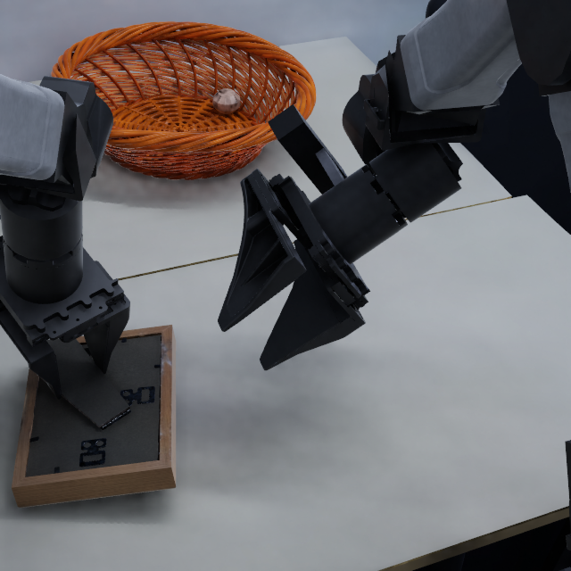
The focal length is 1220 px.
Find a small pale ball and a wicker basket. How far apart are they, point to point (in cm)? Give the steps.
Small pale ball: at (229, 102), depth ≈ 139.7 cm
Wicker basket: at (172, 146), depth ≈ 122.8 cm
Gap in the image plane ≈ 8.6 cm
Depth gap = 139.7 − 122.8 = 16.9 cm
Straight-line distance = √(gap in the image plane² + depth gap²) = √(8.6² + 16.9²) = 19.0 cm
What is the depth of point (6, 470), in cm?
95.0
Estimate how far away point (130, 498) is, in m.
0.937
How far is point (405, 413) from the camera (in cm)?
103.7
